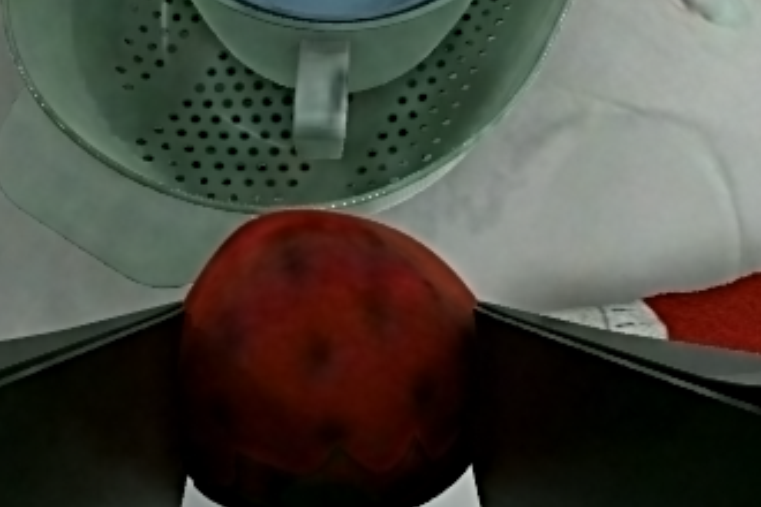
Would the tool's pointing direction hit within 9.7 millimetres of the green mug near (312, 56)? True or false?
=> False
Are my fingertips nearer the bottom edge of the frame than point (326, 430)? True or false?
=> False
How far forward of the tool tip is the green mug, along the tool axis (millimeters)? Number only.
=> 127
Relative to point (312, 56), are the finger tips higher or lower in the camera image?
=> Lower
